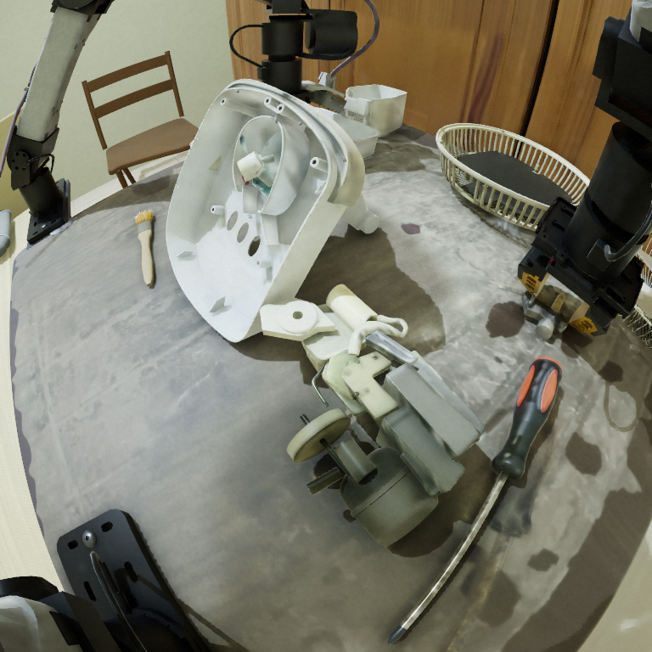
[INFO] range to the cream fan guard located at (446, 129): 41 centimeters
[INFO] deeper of the fan motor assembly located at (429, 463) and the spot at (345, 392): The spot at (345, 392)
[INFO] 3D distance between the fan motor assembly located at (429, 463) and the white plastic fan housing located at (292, 162): 20 centimeters
[INFO] line length the cream fan guard located at (446, 129) to the small bristle brush located at (142, 225): 43 centimeters
[INFO] excess range of the small bristle brush located at (142, 225) relative to the white plastic fan housing located at (292, 162): 14 centimeters
[INFO] the spot at (422, 305) depth value: 29 centimeters
[INFO] the spot at (180, 632) depth estimate: 12 centimeters
